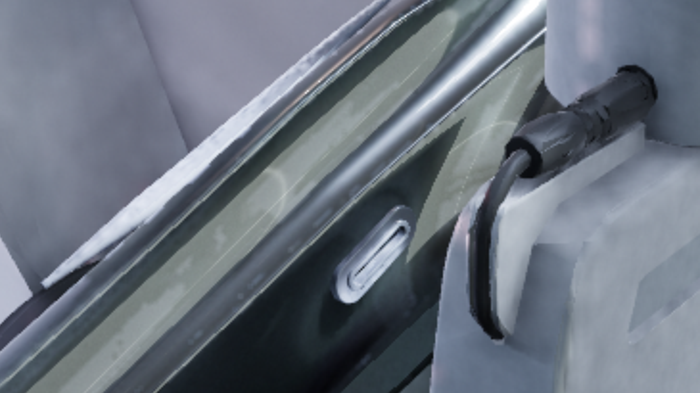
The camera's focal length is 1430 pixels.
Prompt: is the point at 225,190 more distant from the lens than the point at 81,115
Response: No.

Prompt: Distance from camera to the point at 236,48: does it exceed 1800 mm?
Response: No.

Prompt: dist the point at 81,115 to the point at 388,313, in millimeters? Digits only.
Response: 633

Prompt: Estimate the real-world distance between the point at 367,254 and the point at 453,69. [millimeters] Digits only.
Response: 90

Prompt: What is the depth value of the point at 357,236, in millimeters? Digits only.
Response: 543

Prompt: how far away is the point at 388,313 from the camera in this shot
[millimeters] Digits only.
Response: 564

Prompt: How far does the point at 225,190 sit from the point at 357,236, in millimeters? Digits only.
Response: 60

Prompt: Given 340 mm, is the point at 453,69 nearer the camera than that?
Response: No.

